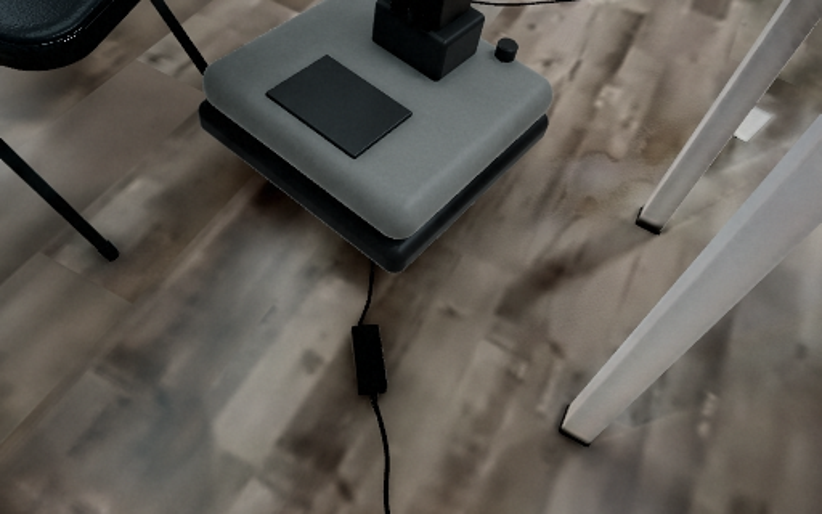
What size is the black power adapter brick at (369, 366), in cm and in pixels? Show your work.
True span ≈ 11.5 cm
Opposite edges: (364, 324), (373, 393)
Apparent span = √((373 − 364)² + (393 − 324)²) = 70 px
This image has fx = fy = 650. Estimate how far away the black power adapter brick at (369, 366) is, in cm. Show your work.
Distance from the camera = focal length × true span / apparent span = 650 × 11.5 / 70 = 106.8 cm
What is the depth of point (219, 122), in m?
1.152
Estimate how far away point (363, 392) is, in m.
1.009
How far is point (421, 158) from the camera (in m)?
1.044
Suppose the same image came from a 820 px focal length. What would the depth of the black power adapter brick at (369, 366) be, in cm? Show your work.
Distance from the camera = focal length × true span / apparent span = 820 × 11.5 / 70 = 134.7 cm
